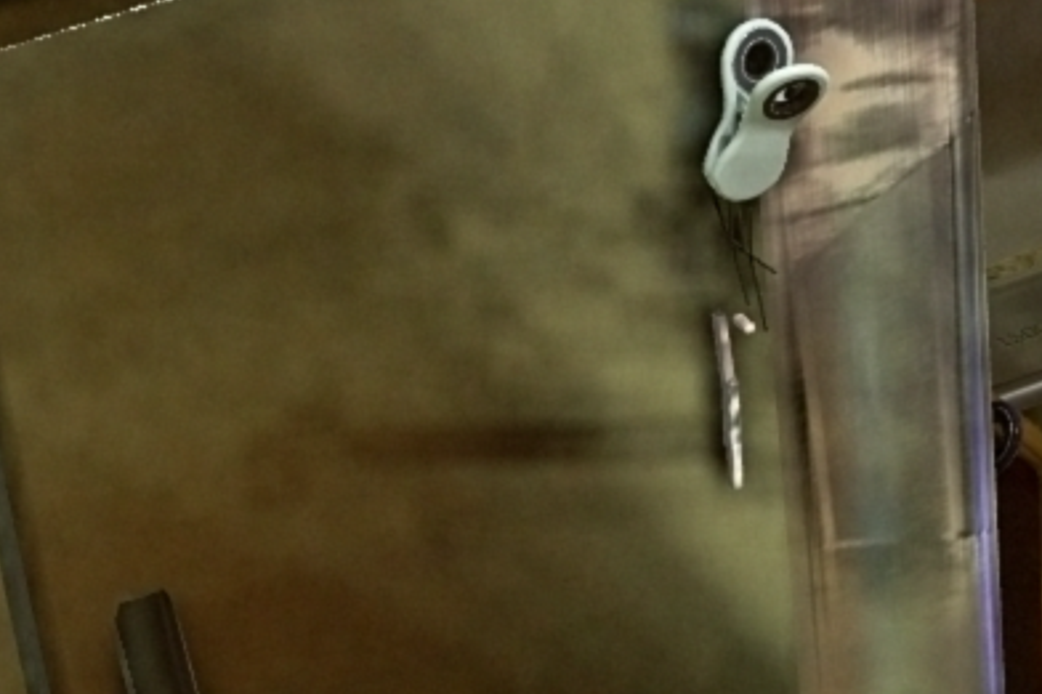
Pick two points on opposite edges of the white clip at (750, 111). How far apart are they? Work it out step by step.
True span ≈ 6.5 cm
Endpoints: (710, 186), (789, 42)
Span in the image = √((789 − 710)² + (186 − 42)²) = 164 px
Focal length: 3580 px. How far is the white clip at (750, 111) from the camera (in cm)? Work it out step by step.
Depth = focal length × true span / span in the image = 3580 × 6.5 / 164 = 141.9 cm
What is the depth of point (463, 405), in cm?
146.4
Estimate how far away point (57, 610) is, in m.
1.427
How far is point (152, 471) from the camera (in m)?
1.417
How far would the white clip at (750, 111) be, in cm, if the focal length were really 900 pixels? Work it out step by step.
Depth = focal length × true span / span in the image = 900 × 6.5 / 164 = 35.7 cm
